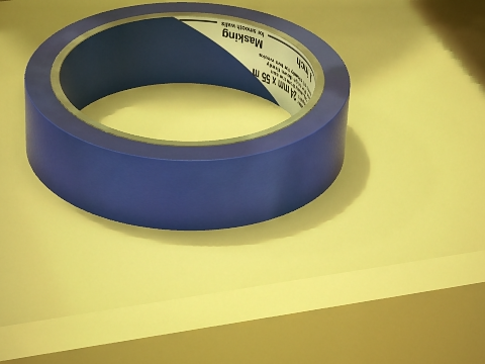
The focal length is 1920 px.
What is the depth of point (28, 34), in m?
0.641
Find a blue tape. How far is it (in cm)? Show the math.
Pixel: (188, 29)
Edge pixels: (25, 116), (347, 116)
Size in the image = 347 - 25 = 322 px
Real size: about 9.3 cm
Depth = focal length * real size / size in the image = 1920 * 9.3 / 322 = 55.5 cm
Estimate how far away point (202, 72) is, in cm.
61.4
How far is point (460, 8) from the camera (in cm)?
67.0
